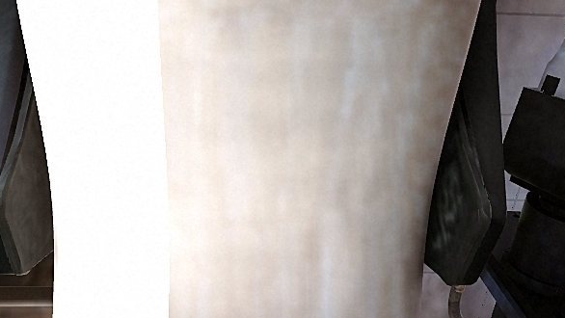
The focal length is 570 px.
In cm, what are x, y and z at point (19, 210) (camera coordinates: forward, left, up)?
(6.9, 3.3, -0.6)

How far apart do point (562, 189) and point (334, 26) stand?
1.235 ft

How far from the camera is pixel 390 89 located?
2.43 inches

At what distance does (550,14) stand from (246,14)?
0.92m

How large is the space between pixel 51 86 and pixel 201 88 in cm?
1.7

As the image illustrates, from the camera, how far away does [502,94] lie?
91.0cm

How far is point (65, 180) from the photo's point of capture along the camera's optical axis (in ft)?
0.21

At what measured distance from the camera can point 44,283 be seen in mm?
677

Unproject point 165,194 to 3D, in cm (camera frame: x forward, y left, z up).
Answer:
(6.1, 1.3, -0.4)

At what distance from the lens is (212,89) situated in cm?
5.7

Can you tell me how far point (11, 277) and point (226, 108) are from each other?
2.175 ft

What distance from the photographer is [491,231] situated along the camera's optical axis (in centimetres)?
7.1

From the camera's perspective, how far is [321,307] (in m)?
0.07

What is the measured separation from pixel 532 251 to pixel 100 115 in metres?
0.43

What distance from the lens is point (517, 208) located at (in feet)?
3.27

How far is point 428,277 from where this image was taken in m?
1.04

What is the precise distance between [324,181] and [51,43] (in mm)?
32

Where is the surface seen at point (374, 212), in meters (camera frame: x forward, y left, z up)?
(0.068, -0.011, -0.006)
